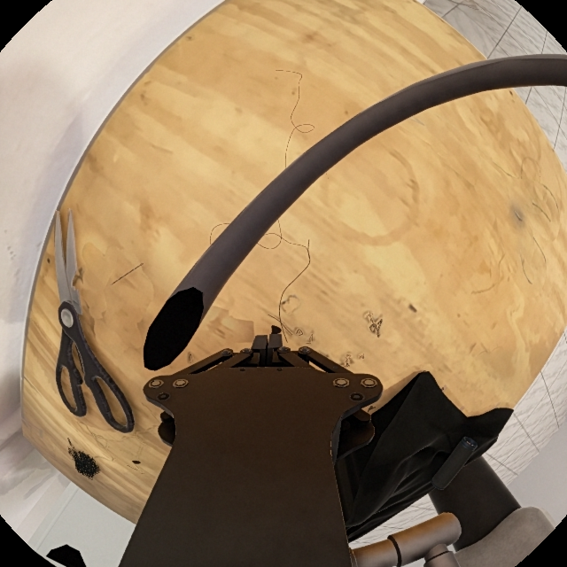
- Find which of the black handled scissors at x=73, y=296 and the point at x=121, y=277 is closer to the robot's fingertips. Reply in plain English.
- The point at x=121, y=277.
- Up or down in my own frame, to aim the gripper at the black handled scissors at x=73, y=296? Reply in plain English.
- In the gripper's own frame, the vertical direction toward the black handled scissors at x=73, y=296 is up.
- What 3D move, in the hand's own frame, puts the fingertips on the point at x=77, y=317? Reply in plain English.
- 0.161 metres to the left, 0.007 metres up and 0.006 metres forward to reach the point at x=77, y=317.
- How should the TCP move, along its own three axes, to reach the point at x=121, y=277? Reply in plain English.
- Measured from the fingertips in the tool frame, the point at x=121, y=277 lies 0.108 metres to the left, 0.040 metres up and 0.010 metres forward.
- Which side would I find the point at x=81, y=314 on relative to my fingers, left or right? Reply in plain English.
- Left, no doubt.
